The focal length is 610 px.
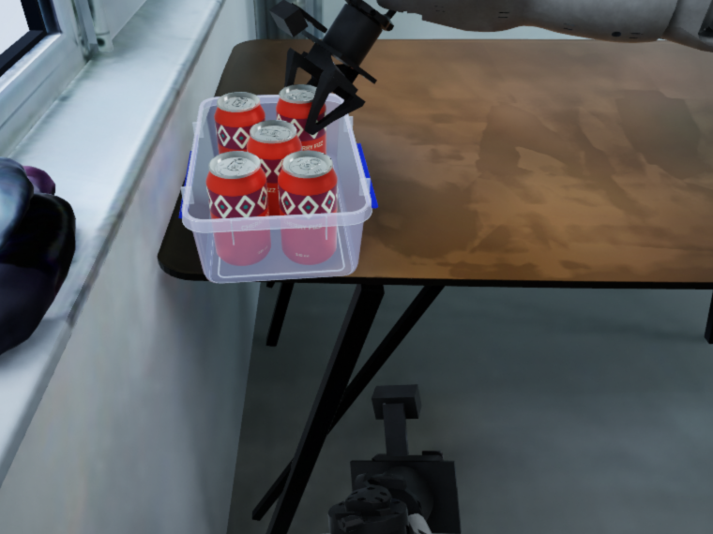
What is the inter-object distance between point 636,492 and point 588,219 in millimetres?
806

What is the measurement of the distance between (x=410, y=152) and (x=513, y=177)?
158 millimetres

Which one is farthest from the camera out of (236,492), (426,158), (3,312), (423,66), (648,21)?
(236,492)

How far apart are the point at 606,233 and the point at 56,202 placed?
0.631 metres

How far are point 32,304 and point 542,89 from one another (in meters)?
0.993

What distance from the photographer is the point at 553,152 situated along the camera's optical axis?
37.09 inches

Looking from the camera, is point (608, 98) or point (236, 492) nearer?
point (608, 98)

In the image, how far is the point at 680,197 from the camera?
0.851m

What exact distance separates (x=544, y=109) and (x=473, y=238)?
41.9cm

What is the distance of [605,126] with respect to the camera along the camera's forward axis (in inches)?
39.88

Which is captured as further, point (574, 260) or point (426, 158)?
point (426, 158)

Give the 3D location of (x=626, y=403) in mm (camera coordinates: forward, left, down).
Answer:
(1511, -650, 328)

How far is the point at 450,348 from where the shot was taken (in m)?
1.631

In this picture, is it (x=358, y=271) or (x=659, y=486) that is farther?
(x=659, y=486)

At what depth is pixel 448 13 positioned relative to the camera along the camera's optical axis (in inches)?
29.06

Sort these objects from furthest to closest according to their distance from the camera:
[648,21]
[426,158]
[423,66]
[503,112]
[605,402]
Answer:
[605,402], [423,66], [503,112], [426,158], [648,21]

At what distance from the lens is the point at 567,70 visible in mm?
1199

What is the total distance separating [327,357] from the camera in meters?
1.594

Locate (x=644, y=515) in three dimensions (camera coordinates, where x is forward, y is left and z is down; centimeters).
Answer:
(128.8, -58.9, 50.9)

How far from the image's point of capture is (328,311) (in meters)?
1.727

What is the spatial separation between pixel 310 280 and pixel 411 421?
840 mm

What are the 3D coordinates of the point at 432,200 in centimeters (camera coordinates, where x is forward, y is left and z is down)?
(82.8, -10.1, -8.9)

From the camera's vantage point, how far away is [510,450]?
1398mm
